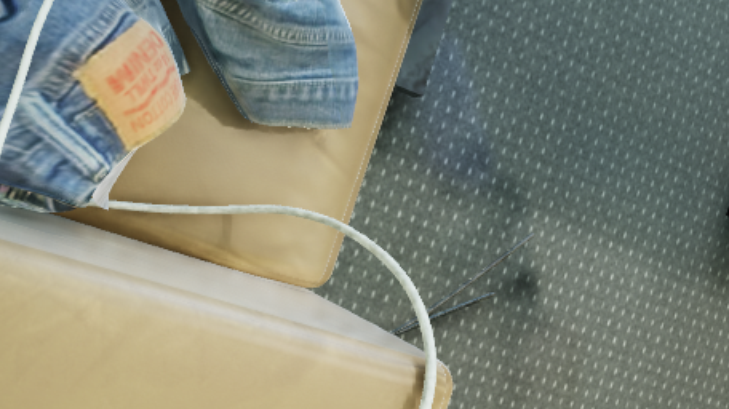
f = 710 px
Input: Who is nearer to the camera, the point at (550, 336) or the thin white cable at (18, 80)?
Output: thin white cable at (18, 80)
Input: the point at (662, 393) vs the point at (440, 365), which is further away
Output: point at (662, 393)
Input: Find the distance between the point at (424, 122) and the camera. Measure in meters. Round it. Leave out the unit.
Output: 1.2
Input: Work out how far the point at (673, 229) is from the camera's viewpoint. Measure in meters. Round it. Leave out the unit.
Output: 1.4
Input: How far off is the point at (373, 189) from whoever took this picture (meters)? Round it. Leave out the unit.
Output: 1.2
